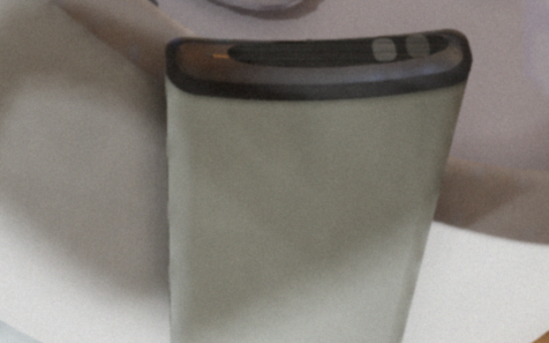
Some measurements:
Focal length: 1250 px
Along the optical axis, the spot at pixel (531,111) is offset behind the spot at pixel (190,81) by 9.0 centimeters.
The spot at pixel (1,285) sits 17.0 centimeters from the camera.
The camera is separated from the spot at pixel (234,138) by 12.9 centimeters.
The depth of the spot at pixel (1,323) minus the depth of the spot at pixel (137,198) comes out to 2.5 centimeters.
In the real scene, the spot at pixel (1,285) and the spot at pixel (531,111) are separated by 9.6 centimeters, point to point.
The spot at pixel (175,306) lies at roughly 15.7 centimeters from the camera.
